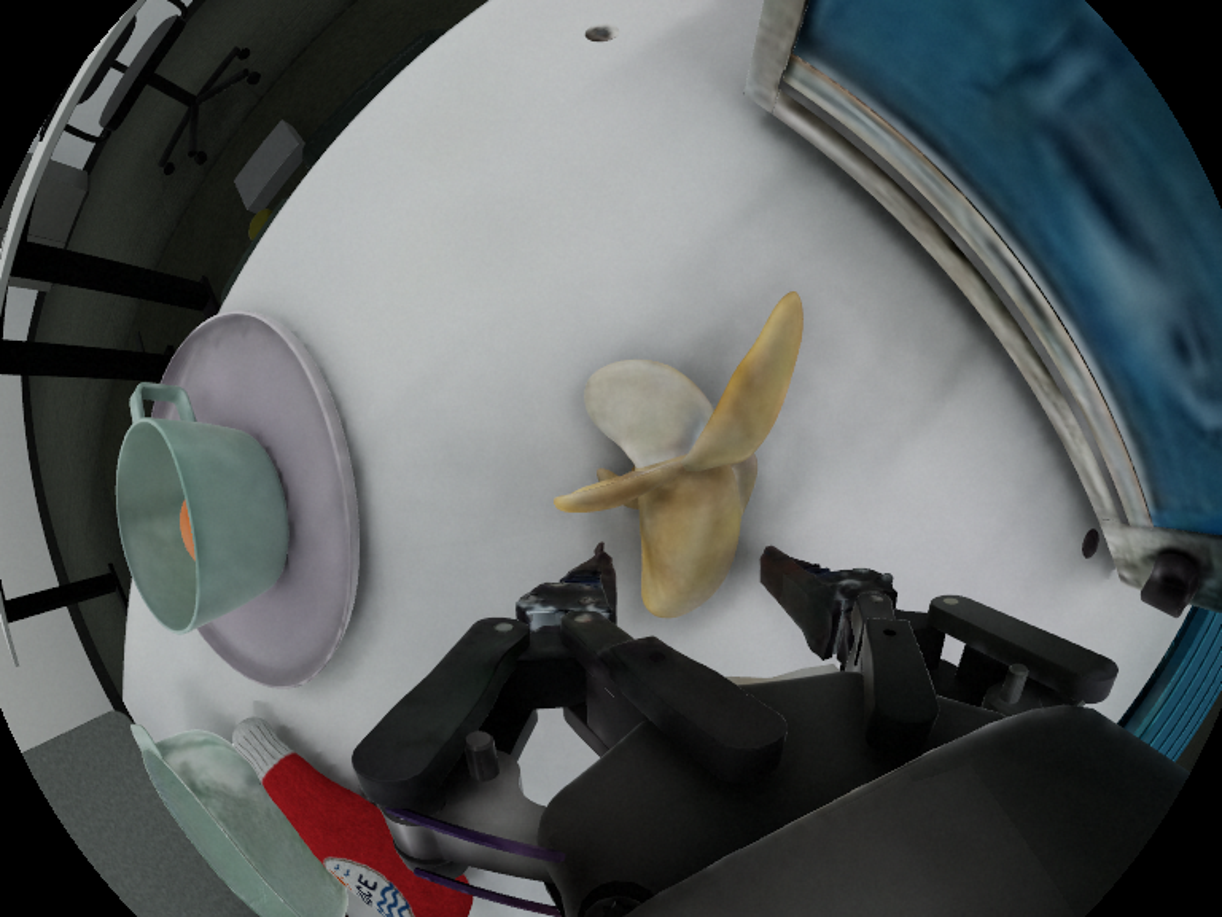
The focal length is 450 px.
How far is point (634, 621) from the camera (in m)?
0.211
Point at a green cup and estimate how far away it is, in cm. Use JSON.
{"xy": [171, 470], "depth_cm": 21.3}
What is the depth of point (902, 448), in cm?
18.7
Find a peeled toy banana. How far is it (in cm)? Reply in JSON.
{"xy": [665, 443], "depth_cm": 16.4}
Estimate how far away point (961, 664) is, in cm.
8.7
